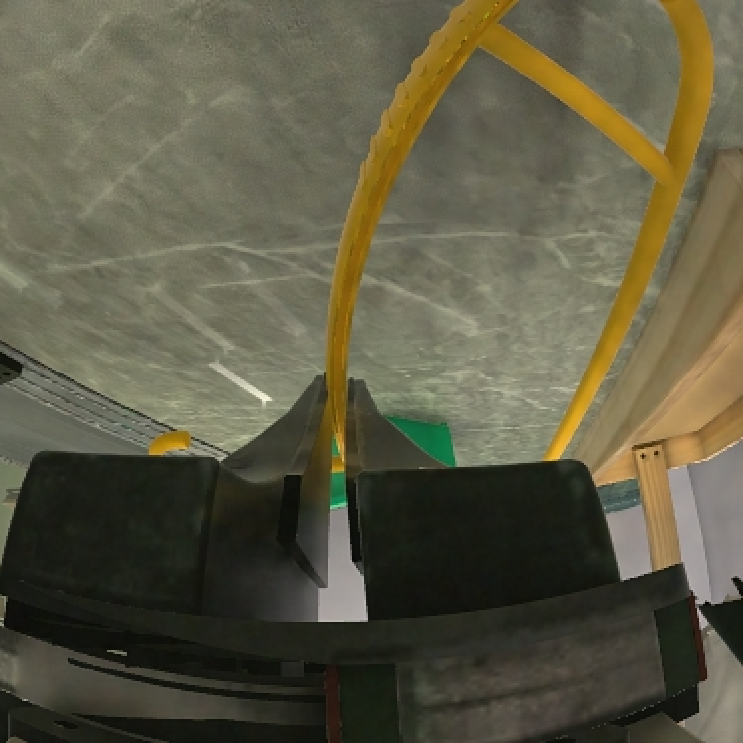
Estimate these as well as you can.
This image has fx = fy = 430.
gripper lateral delta to the wooden rack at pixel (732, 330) ... right 183 mm
the wooden rack z distance from camera ... 157 mm
